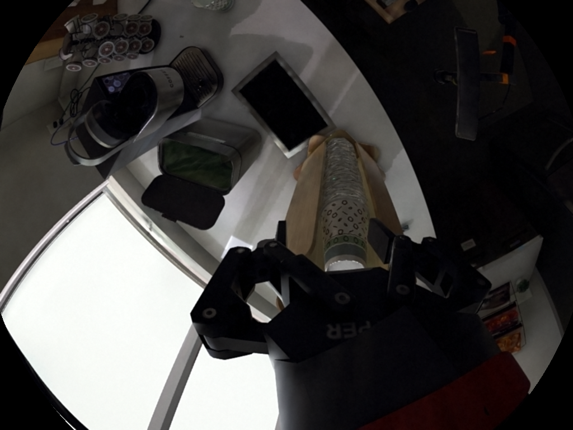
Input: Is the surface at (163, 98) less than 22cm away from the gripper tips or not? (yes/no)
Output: no
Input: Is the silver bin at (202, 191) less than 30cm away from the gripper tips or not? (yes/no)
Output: no
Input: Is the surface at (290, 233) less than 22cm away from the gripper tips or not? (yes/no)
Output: yes
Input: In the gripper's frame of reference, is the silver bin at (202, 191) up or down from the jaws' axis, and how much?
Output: 5.6cm down
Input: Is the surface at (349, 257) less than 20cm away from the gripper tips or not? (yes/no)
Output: yes
